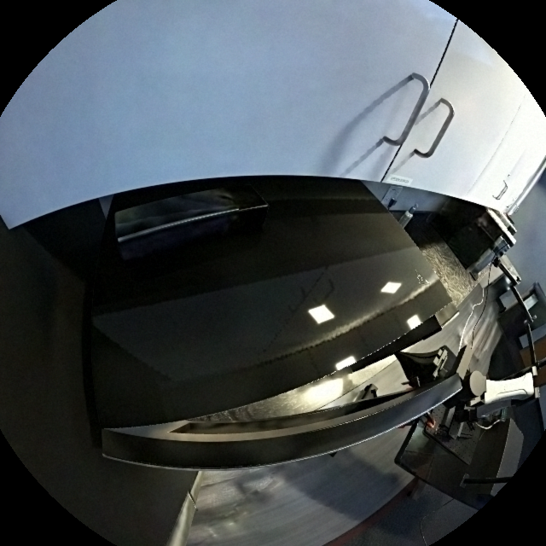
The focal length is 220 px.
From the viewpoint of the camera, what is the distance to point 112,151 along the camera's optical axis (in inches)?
4.87

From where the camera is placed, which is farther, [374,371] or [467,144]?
[374,371]

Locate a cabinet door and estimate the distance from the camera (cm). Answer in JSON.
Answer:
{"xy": [497, 177], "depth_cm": 45.2}

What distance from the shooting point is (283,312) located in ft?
0.821

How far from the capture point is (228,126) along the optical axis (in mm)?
154

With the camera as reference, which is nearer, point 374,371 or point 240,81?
point 240,81

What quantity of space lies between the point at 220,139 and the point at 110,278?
8.25 inches

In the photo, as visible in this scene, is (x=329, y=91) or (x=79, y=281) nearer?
(x=329, y=91)

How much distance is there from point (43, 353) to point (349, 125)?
1.430 feet

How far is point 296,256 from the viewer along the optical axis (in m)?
0.306

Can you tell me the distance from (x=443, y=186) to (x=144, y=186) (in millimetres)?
563

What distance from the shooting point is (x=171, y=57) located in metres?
0.086

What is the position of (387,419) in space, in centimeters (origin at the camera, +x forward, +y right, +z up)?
(19.2, 13.7, -17.5)

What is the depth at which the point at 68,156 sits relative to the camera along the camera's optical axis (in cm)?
10.3

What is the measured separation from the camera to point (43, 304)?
16.0 centimetres

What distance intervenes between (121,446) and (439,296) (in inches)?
20.91

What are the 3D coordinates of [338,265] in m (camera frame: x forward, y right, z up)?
(0.315, 0.098, 0.011)

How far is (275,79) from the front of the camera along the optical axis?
0.129 metres
